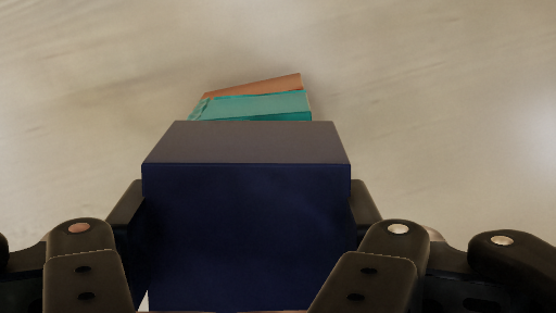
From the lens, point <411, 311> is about 0.10 metres away.
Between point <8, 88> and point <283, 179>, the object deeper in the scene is point <8, 88>.
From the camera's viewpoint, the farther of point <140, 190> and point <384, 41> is point <384, 41>.
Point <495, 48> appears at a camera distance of 0.31 metres.
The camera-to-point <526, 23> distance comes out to 0.31 metres.
